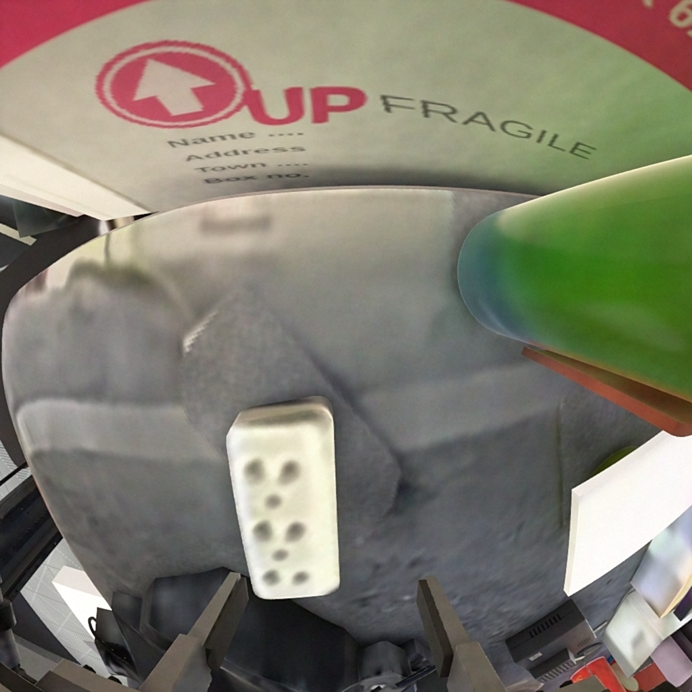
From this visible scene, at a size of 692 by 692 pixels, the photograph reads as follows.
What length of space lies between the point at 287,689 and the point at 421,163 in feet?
0.989

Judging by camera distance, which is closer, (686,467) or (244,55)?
(244,55)

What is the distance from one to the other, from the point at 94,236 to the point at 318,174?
557 mm

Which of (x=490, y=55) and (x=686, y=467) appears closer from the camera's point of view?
(x=490, y=55)

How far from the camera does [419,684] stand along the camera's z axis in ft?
0.661

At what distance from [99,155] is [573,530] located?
28.9cm

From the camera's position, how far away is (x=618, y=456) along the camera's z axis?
0.572 feet

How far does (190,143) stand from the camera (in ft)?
0.364

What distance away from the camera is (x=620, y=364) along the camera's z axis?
0.067 m

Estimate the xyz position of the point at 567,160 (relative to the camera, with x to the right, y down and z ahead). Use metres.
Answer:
(0.095, -0.080, 0.116)

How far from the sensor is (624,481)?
5.49 inches

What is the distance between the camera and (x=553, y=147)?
0.353ft

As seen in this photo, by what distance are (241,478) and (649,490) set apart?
230mm

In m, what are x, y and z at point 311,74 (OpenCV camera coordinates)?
(-0.010, -0.074, 0.077)

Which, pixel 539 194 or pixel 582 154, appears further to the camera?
pixel 539 194

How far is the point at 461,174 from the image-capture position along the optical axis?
0.150 meters

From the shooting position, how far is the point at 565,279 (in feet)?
0.246
